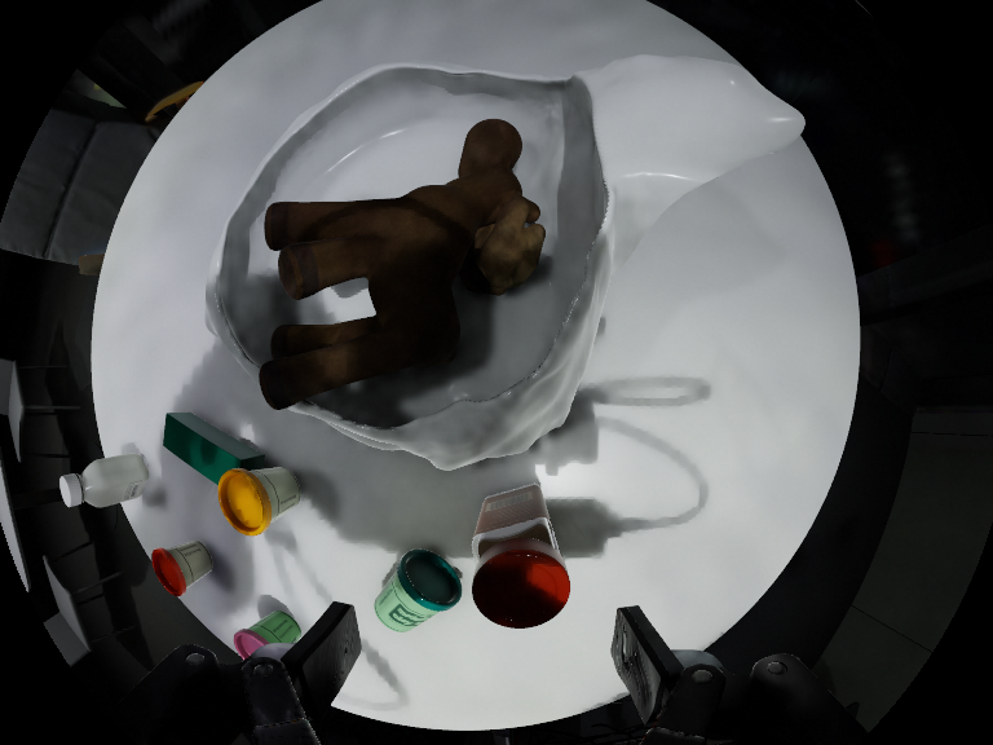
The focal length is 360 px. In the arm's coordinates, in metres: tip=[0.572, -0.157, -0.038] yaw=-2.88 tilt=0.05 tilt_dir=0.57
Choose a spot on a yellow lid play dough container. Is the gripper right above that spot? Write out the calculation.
Yellow lid play dough container: at (288, 499)
Spot straight below the gripper: (490, 576)
Offset right in the image ≈ -0.161 m
Offset up in the image ≈ -0.006 m, ignoring height (the point only appears above the landing spot because of the viewpoint)
Image right, in the arm's axes = (cos(yaw), sin(yaw)) = (cos(-2.88), sin(-2.88)) = (-0.966, -0.259)
Image up, in the arm's axes = (-sin(yaw), cos(yaw)) = (0.259, -0.966)
Move = offset right × image right + offset up × image up = -0.161 × (-0.966, -0.259) + (-0.006) × (0.259, -0.966) = (0.154, 0.047) m
Goal = tip + move = (0.572, -0.157) + (0.154, 0.047) = (0.726, -0.110) m
Length of the move = √(0.154² + 0.047²) = 0.161 m
Lined up (within 0.02 m)? 0.161 ≥ 0.02, so no
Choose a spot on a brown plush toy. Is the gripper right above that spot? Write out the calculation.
Brown plush toy: at (463, 217)
Spot straight below the gripper: (490, 576)
Offset right in the image ≈ -0.020 m
Offset up in the image ≈ 0.180 m
Image right, in the arm's axes = (cos(yaw), sin(yaw)) = (cos(-2.88), sin(-2.88)) = (-0.966, -0.259)
Image up, in the arm's axes = (-sin(yaw), cos(yaw)) = (0.259, -0.966)
Move = offset right × image right + offset up × image up = -0.020 × (-0.966, -0.259) + 0.180 × (0.259, -0.966) = (0.066, -0.169) m
Goal = tip + move = (0.572, -0.157) + (0.066, -0.169) = (0.638, -0.326) m
Length of the move = √(0.066² + (-0.169)²) = 0.181 m
Lined up (within 0.02 m)? 0.181 ≥ 0.02, so no
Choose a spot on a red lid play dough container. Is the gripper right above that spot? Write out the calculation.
Red lid play dough container: at (192, 551)
Spot straight below the gripper: (490, 576)
Offset right in the image ≈ -0.302 m
Offset up in the image ≈ -0.086 m, ignoring height (the point only appears above the landing spot because of the viewpoint)
Image right, in the arm's axes = (cos(yaw), sin(yaw)) = (cos(-2.88), sin(-2.88)) = (-0.966, -0.259)
Image up, in the arm's axes = (-sin(yaw), cos(yaw)) = (0.259, -0.966)
Move = offset right × image right + offset up × image up = -0.302 × (-0.966, -0.259) + (-0.086) × (0.259, -0.966) = (0.269, 0.161) m
Goal = tip + move = (0.572, -0.157) + (0.269, 0.161) = (0.841, 0.004) m
Length of the move = √(0.269² + 0.161²) = 0.313 m
Lined up (within 0.02 m)? 0.313 ≥ 0.02, so no
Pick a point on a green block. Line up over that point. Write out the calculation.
Green block: at (208, 441)
Spot straight below the gripper: (490, 576)
Offset right in the image ≈ -0.238 m
Offset up in the image ≈ 0.035 m
Image right, in the arm's axes = (cos(yaw), sin(yaw)) = (cos(-2.88), sin(-2.88)) = (-0.966, -0.259)
Image up, in the arm's axes = (-sin(yaw), cos(yaw)) = (0.259, -0.966)
Move = offset right × image right + offset up × image up = -0.238 × (-0.966, -0.259) + 0.035 × (0.259, -0.966) = (0.239, 0.028) m
Goal = tip + move = (0.572, -0.157) + (0.239, 0.028) = (0.811, -0.129) m
Length of the move = √(0.239² + 0.028²) = 0.241 m
Lined up to begin with (within 0.02 m)? 0.241 ≥ 0.02, so no
